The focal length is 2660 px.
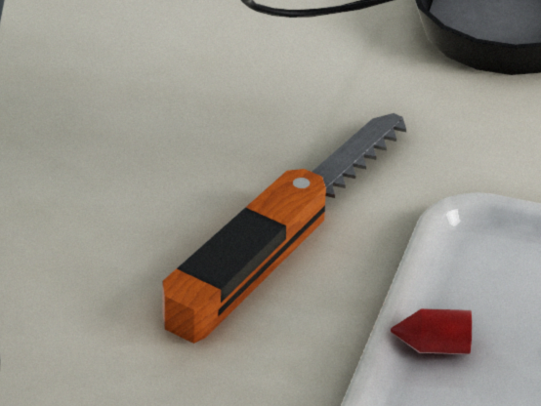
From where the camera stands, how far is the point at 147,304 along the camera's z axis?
1.198 metres

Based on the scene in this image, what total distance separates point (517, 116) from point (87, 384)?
0.283 metres

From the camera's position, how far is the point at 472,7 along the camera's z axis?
1.381 m

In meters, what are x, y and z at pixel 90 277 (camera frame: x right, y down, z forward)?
(-0.082, 0.034, 1.211)

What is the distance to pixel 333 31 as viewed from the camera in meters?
1.367

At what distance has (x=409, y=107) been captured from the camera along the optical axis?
51.87 inches

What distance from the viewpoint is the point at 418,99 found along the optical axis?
4.342 ft

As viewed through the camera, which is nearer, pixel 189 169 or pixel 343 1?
pixel 189 169

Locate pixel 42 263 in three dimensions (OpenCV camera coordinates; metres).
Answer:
(-0.104, 0.028, 1.219)

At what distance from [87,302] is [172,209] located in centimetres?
7.7

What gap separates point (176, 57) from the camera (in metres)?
1.347

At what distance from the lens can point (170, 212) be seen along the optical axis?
4.100 feet

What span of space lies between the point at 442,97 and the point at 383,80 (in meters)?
0.032

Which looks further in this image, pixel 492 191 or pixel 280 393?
pixel 492 191

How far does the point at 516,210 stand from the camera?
4.061 ft

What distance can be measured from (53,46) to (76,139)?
3.10 inches

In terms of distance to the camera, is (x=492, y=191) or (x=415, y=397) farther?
(x=492, y=191)
